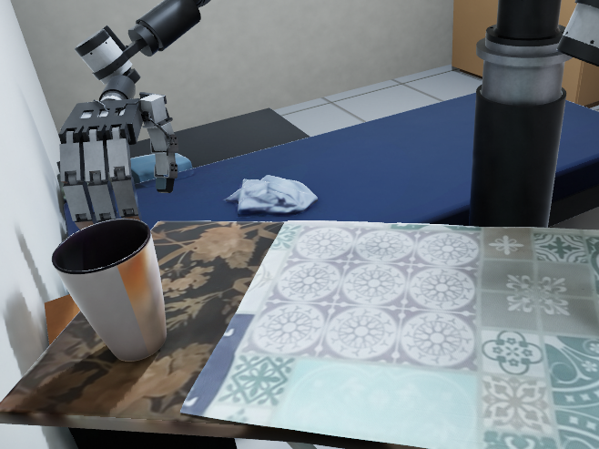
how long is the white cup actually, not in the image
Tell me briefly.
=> It measures roughly 14.6 centimetres.
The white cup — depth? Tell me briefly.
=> Estimated at 52.0 centimetres.
